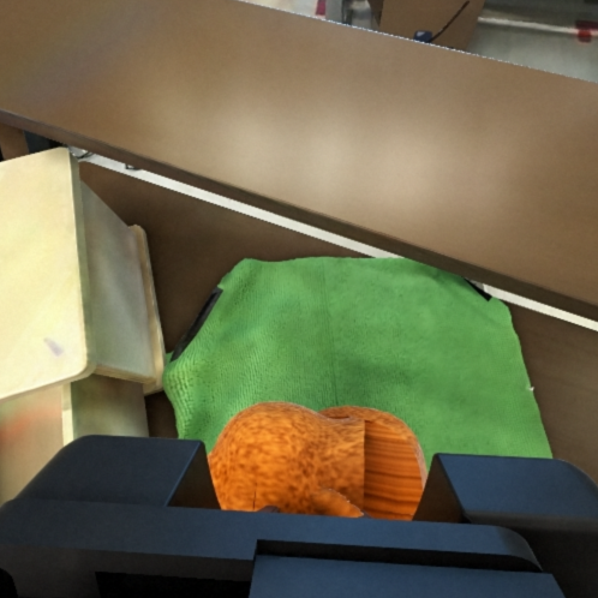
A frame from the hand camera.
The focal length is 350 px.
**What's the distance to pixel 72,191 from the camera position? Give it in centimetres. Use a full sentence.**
The depth of pixel 72,191 is 21.5 centimetres.

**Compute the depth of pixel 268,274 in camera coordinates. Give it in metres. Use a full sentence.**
Relative to the camera, pixel 268,274 sits at a depth of 0.307 metres.

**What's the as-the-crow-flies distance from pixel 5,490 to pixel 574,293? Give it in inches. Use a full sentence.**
Pixel 5,490 and pixel 574,293 sit about 14.5 inches from each other.

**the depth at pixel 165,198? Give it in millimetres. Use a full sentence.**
Pixel 165,198 lies at roughly 341 millimetres from the camera.

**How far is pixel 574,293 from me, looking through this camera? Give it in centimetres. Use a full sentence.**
The depth of pixel 574,293 is 16.1 centimetres.

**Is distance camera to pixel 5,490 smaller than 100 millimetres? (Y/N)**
N

